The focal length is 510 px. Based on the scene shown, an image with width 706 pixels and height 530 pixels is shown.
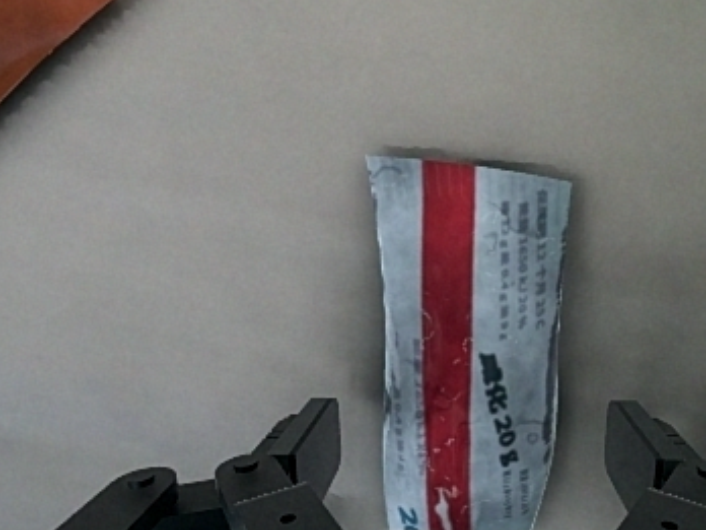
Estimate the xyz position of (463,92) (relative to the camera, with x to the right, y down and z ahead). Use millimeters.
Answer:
(32, -46, 144)

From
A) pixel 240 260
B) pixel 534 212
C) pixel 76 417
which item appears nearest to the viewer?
pixel 534 212

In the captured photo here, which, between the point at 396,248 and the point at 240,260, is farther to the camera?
the point at 240,260

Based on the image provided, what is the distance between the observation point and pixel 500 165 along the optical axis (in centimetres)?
14.5

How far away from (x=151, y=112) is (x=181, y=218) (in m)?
0.030

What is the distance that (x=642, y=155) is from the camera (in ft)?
0.446

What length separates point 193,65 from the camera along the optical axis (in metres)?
0.160

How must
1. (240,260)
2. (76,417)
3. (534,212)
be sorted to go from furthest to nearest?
(76,417) → (240,260) → (534,212)

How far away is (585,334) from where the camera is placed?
0.148 metres

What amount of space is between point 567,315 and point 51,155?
0.526 ft

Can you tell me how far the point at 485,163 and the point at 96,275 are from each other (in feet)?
0.414

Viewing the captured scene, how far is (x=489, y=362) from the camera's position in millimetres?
140

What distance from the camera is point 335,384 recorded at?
0.557 ft

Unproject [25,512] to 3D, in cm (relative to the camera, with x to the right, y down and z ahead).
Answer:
(-12.0, 9.5, 20.8)

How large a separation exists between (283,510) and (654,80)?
137 millimetres

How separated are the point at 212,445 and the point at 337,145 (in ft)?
0.364

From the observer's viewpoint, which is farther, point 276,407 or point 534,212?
point 276,407

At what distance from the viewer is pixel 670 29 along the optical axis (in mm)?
129

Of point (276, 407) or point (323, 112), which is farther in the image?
point (276, 407)

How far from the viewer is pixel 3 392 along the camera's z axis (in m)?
0.198

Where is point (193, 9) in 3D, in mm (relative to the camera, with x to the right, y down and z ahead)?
(-39, -66, 157)

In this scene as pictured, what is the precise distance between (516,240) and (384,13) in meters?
0.069

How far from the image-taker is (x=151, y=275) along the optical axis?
17.6 centimetres
